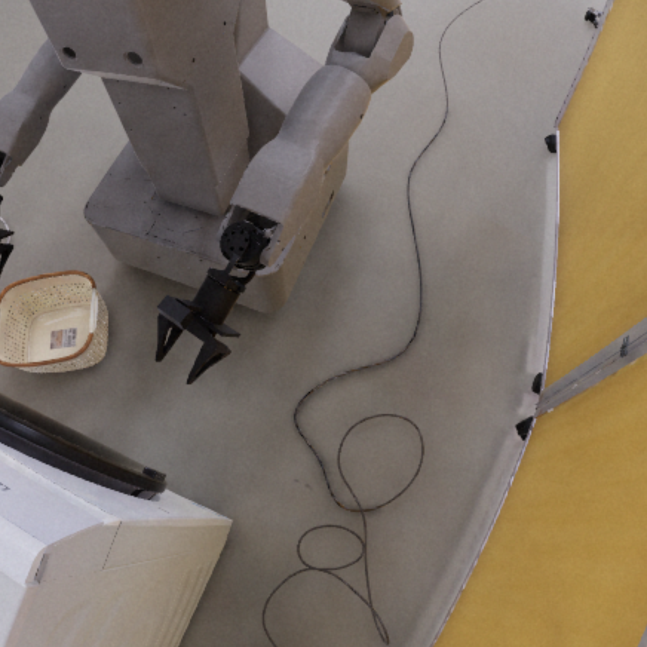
The distance of the white washing machine @ (34, 566) from the cream laundry basket @ (48, 345) is about 107.8cm.
The camera is separated from the cream laundry basket @ (48, 345) by 119.8cm.
The white washing machine @ (34, 566) has a depth from the camera of 26.7cm.
For the point at (445, 168) versus the point at (304, 76), closer to the camera is the point at (304, 76).
As the crow flies, the point at (445, 168) to the point at (468, 0) is 102.2cm.
Depth-wise, of the point at (211, 239) and the point at (379, 263), the nearer is the point at (211, 239).
